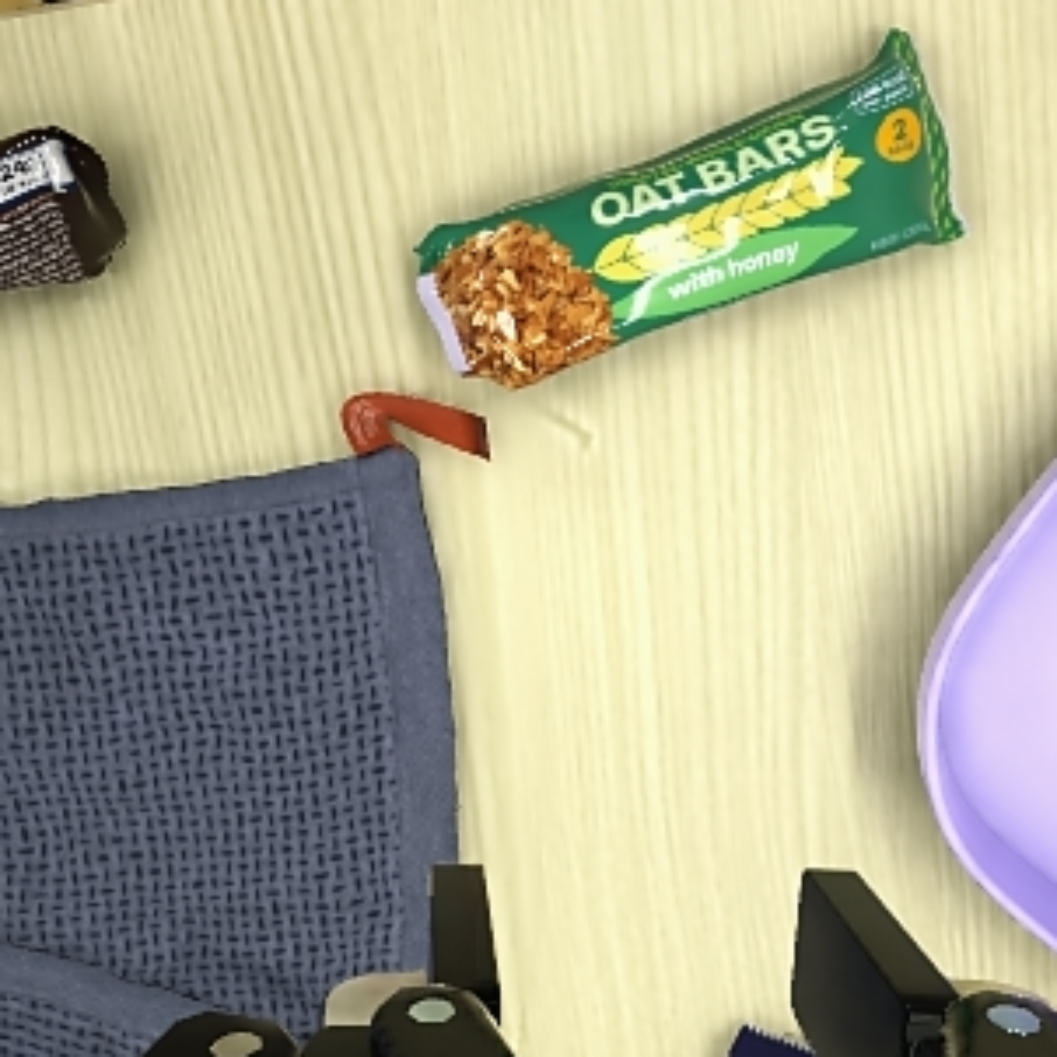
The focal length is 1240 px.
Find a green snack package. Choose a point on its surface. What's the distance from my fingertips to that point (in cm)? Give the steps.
Where the fingertips would meet: pixel (637, 929), depth ≈ 16.8 cm
Green snack package: pixel (890, 173), depth ≈ 28.0 cm
Ahead = object depth − fingertip depth = 28.0 − 16.8 = 11.2 cm
Right of the fingertips ≈ 7.5 cm
Down from the fingertips ≈ -14.8 cm
Straight-line distance = √(ahead² + right² + down²) = √(11.2² + 7.5² + (-14.8)²) = 20.0 cm
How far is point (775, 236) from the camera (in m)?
0.28
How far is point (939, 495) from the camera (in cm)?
31.8
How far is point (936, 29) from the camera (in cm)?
29.3
